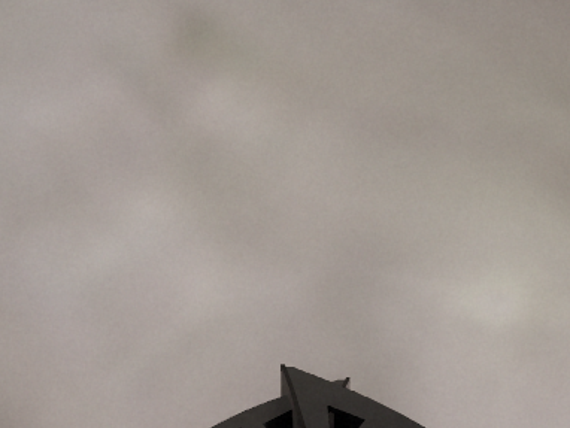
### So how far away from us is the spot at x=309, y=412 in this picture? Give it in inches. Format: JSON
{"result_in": 4.0}

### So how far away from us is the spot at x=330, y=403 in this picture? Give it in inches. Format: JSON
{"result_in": 4.1}

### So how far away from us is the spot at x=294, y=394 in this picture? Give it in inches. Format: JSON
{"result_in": 4.2}

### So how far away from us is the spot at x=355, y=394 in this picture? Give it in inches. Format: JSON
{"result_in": 4.2}

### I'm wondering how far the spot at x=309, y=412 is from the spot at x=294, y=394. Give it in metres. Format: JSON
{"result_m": 0.006}

